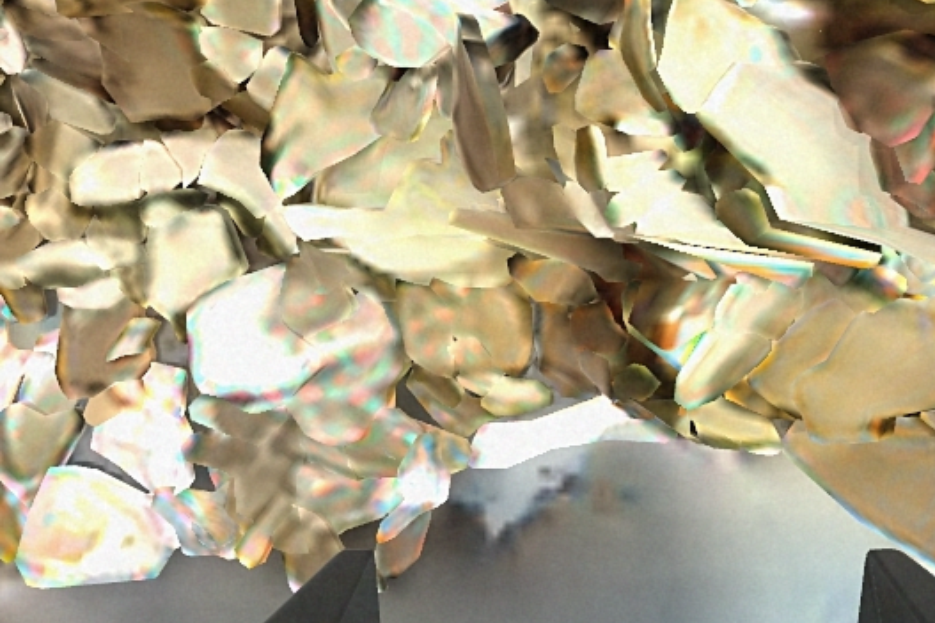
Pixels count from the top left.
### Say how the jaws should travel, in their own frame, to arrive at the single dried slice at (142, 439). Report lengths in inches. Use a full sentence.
Go 3.3 inches to the left, 2.3 inches down and 4.4 inches forward.

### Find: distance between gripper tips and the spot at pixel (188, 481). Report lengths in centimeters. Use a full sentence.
The distance from the fingertips to the spot at pixel (188, 481) is 14.8 centimeters.

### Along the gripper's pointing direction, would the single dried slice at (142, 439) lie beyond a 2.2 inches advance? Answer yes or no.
Yes.

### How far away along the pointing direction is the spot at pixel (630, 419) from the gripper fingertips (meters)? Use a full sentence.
For the fingertips to be even with the spot at pixel (630, 419), the arm must advance 0.109 meters.

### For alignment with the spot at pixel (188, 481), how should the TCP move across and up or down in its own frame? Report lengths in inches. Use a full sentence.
The gripper should go 3.0 inches to the left and 2.6 inches down.

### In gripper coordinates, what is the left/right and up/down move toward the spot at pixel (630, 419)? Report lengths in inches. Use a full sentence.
The gripper should go 0.3 inches to the right and 2.1 inches down.

